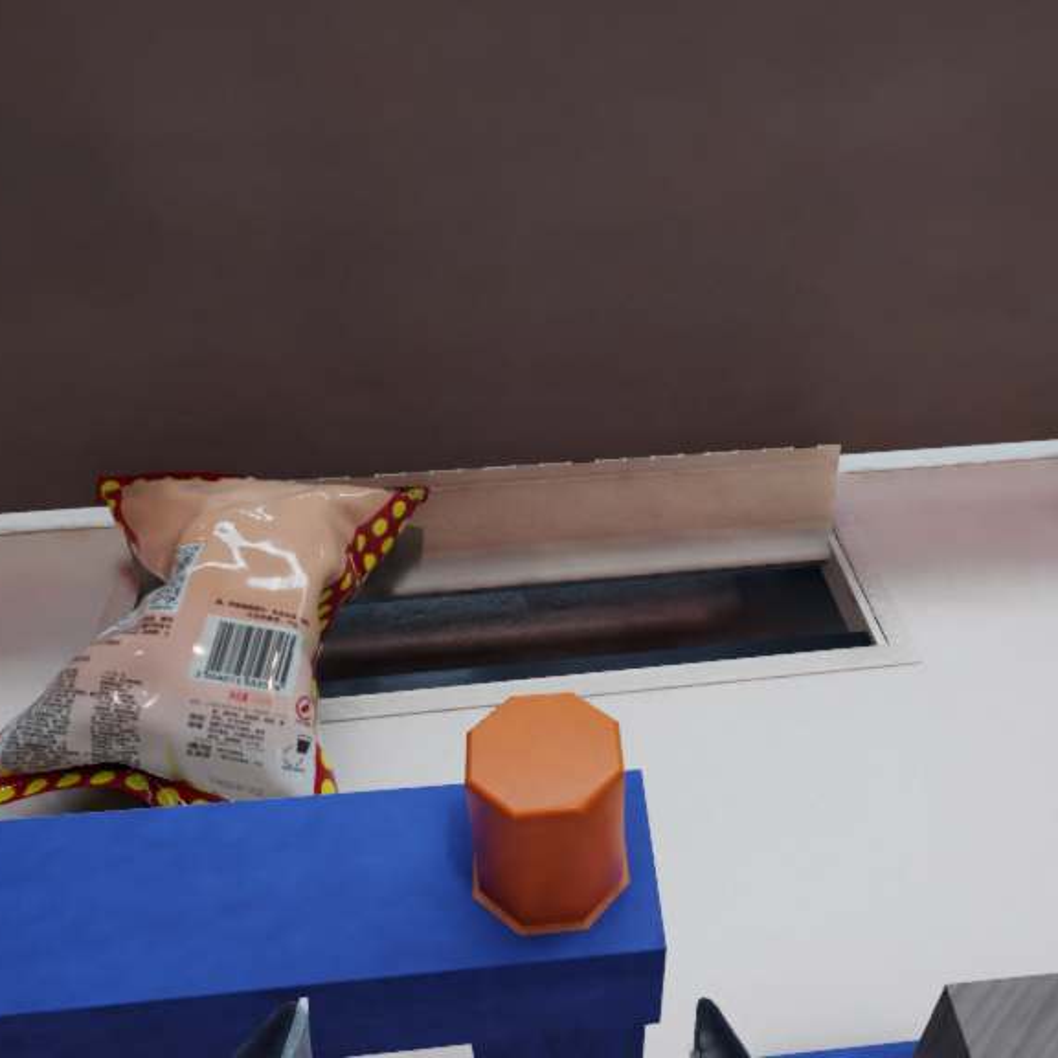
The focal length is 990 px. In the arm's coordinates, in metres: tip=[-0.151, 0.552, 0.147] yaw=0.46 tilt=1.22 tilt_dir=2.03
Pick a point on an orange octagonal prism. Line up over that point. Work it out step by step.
Orange octagonal prism: pixel (551, 849)
Going straight down, the gripper lands: below the image
Gap right in the image ~ 0.002 m
Gap up in the image ~ 0.029 m
Image right, in the arm's axes = (cos(yaw), sin(yaw)) = (cos(0.46), sin(0.46)) = (0.896, 0.444)
Image up, in the arm's axes = (-sin(yaw), cos(yaw)) = (-0.444, 0.896)
Move = gap right * image right + gap up * image up = 0.002 * (0.896, 0.444) + 0.029 * (-0.444, 0.896) = (-0.011, 0.027) m
Target = tip + move = (-0.151, 0.552) + (-0.011, 0.027) = (-0.162, 0.579) m
Length of the move = sqrt((-0.011)**2 + 0.027**2) = 0.029 m
Lined up before moving (within 0.02 m)? 0.029 >= 0.02, so no
